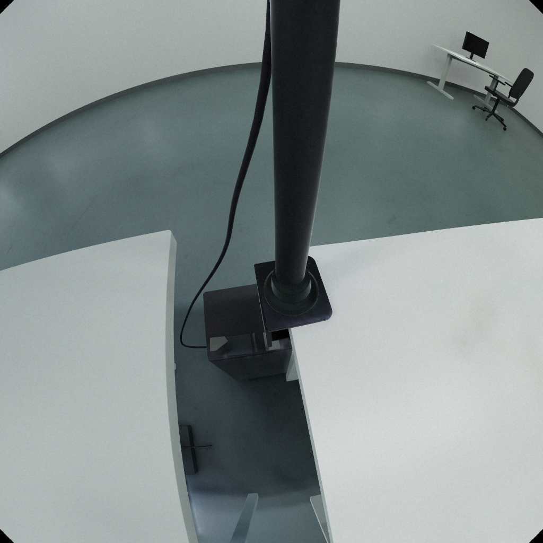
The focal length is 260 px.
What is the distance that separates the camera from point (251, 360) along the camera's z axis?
0.61 m

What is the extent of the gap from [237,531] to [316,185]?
0.73 m

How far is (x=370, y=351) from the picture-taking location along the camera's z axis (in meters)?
0.23

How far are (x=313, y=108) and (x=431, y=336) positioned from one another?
25.3 cm

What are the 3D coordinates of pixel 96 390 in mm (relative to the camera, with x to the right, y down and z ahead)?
(-187, 127, 211)

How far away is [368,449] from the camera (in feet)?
0.60

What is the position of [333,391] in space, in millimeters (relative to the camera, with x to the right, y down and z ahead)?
(57, 111, 215)

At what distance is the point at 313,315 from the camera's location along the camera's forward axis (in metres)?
0.25

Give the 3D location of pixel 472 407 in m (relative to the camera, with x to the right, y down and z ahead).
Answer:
(0.216, 0.146, 0.190)

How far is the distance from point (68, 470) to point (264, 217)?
1.27 metres

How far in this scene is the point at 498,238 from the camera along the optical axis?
30.4cm

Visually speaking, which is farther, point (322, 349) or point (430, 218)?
point (430, 218)

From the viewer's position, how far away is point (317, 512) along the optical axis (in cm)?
52.7

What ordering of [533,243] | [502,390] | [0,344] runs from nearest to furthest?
[502,390] → [0,344] → [533,243]

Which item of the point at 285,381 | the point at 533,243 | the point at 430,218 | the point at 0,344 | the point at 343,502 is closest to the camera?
the point at 343,502

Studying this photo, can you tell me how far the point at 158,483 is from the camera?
167 millimetres

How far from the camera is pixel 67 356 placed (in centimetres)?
22.8

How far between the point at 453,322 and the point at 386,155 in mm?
1784

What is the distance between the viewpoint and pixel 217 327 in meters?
0.59

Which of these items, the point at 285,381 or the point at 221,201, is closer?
the point at 285,381

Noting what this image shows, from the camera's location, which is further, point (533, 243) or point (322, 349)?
point (533, 243)

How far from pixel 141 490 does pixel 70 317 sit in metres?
0.22

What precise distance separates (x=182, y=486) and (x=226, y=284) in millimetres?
965
